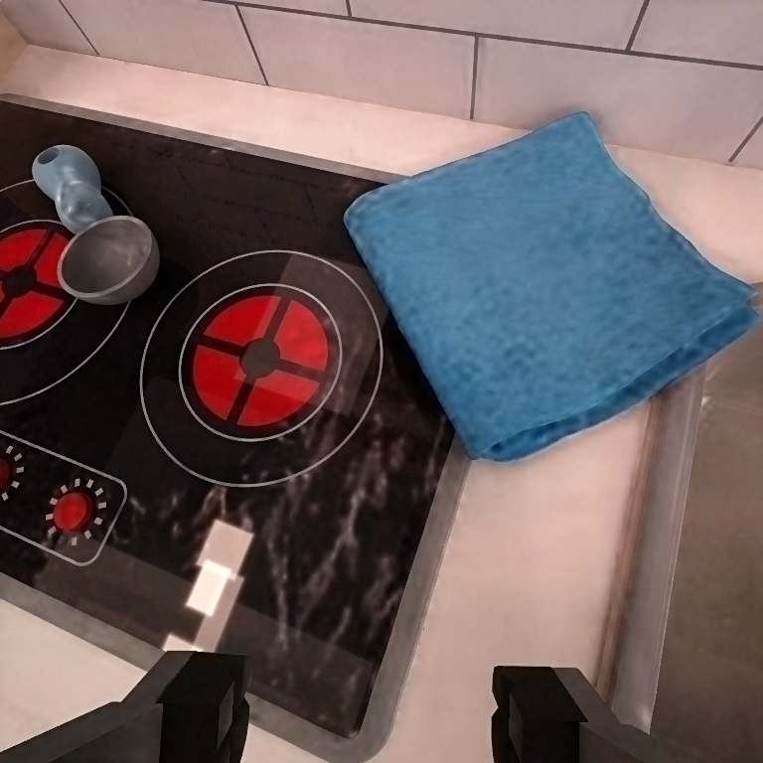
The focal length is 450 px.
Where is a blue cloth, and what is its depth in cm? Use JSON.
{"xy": [549, 245], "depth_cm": 15.8}
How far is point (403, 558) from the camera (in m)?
0.14
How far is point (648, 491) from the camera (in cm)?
13.7
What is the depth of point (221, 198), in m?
0.19
